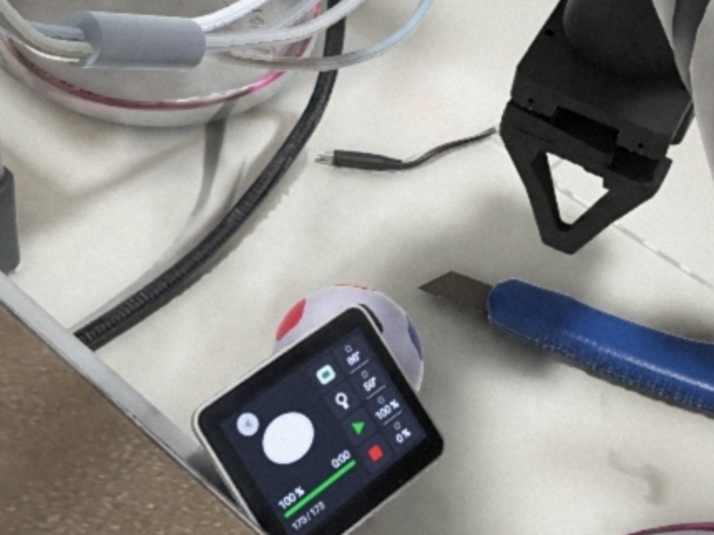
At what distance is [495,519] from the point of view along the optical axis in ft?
2.387

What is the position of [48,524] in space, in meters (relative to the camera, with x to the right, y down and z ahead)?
(-0.108, 0.090, 0.613)

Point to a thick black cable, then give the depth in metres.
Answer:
(210, 240), 0.796 metres

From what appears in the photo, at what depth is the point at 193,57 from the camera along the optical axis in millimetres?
430

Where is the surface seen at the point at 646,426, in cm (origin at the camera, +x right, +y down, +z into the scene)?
(13.1, 7.2, 76.8)

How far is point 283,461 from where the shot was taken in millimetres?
637

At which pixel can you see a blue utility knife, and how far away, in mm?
(653,368), 768 mm

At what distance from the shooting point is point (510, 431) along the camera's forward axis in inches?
29.94

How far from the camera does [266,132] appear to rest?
2.896 ft

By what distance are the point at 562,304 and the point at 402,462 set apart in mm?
161

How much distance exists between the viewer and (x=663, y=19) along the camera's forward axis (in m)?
0.401

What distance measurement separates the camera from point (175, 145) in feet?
2.857

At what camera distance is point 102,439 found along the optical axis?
639 mm
